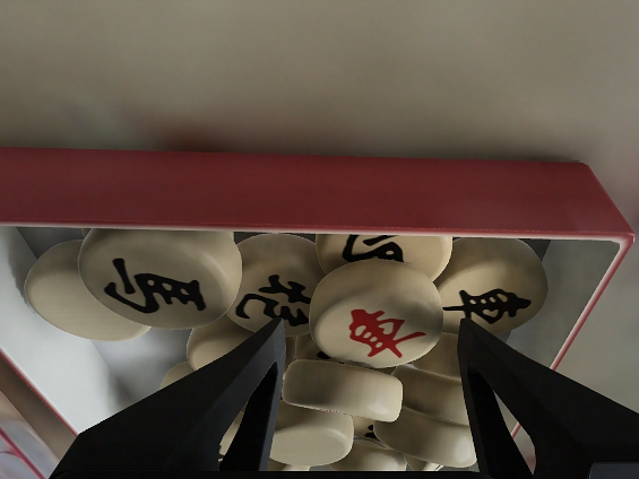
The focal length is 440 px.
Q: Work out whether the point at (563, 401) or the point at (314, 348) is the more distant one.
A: The point at (314, 348)
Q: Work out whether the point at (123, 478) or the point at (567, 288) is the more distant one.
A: The point at (567, 288)
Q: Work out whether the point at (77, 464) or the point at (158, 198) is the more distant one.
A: The point at (158, 198)
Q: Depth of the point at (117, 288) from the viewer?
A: 139 millimeters
